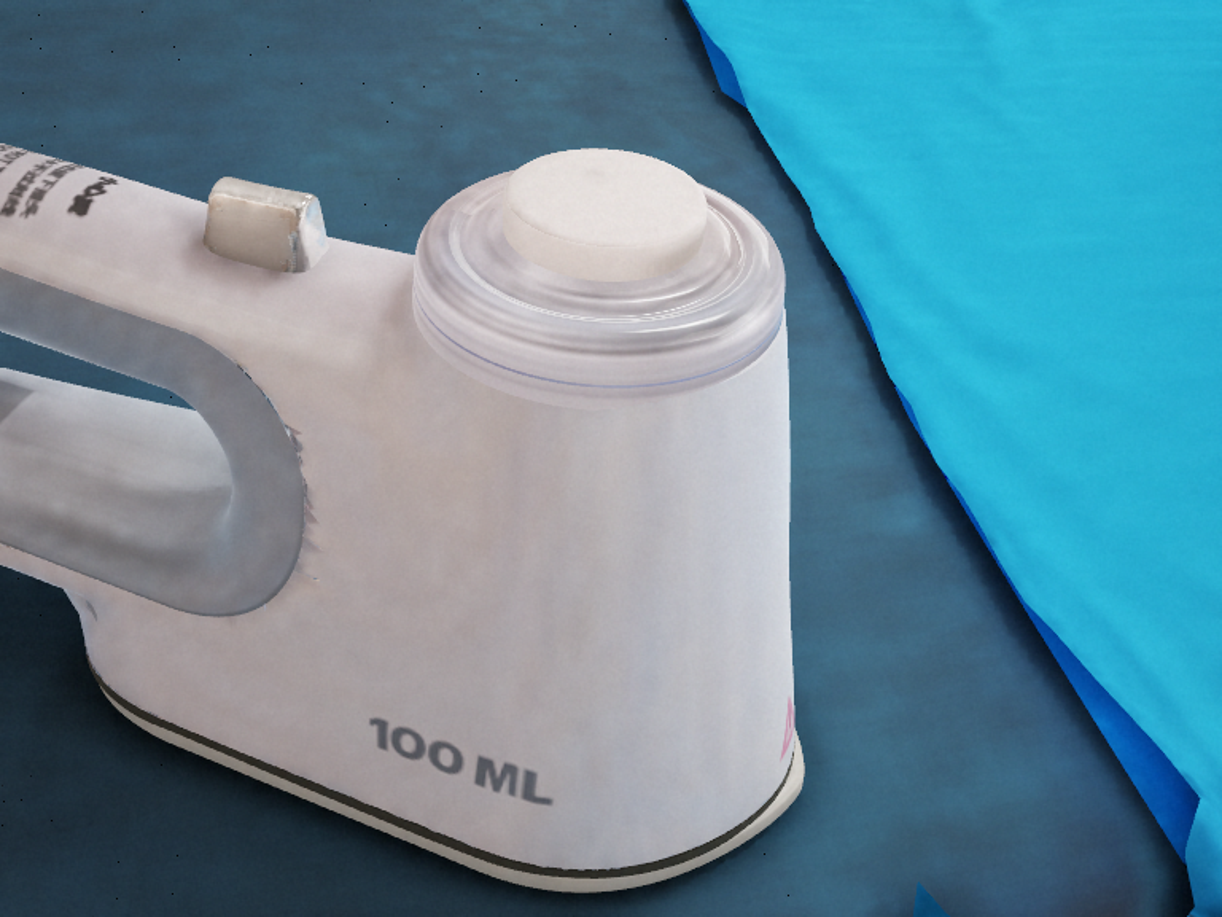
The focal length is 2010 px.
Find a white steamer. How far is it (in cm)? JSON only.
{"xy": [599, 613], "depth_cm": 29.9}
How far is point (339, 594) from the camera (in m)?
0.32
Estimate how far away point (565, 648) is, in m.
0.30
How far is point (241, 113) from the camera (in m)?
0.54
